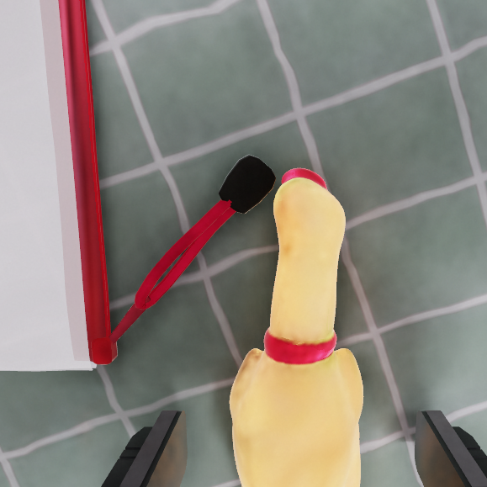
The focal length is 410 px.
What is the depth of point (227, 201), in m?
0.126
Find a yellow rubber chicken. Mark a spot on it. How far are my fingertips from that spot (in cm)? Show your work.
Where the fingertips would meet: pixel (300, 430), depth ≈ 14.1 cm
Yellow rubber chicken: pixel (286, 472), depth ≈ 11.8 cm
Ahead = object depth - fingertip depth = 11.8 - 14.1 = -2.3 cm
Right of the fingertips ≈ -0.5 cm
Down from the fingertips ≈ 0.2 cm
Straight-line distance = √(ahead² + right² + down²) = √((-2.3)² + (-0.5)² + 0.2²) = 2.4 cm
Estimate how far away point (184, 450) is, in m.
0.135
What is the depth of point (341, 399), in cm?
12.2
